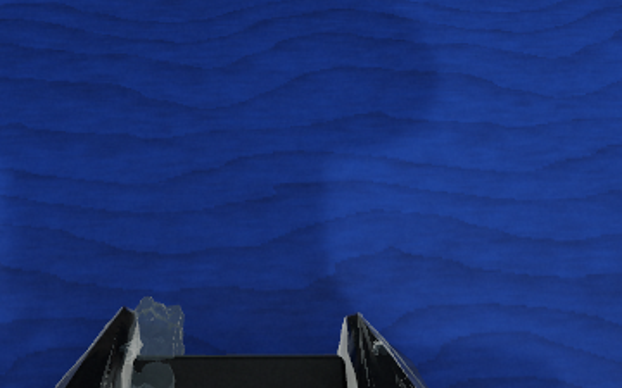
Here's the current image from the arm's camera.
Looking through the camera, the spot at [619, 344] is about 11.6 cm away.
From the lens, the spot at [598, 350] is about 11.5 cm away.
As far as I can tell, the spot at [439, 169] is 12.7 cm from the camera.
The spot at [320, 352] is at a depth of 11.1 cm.
Of the spot at [380, 61] and the spot at [260, 331], the camera is closer to the spot at [260, 331].
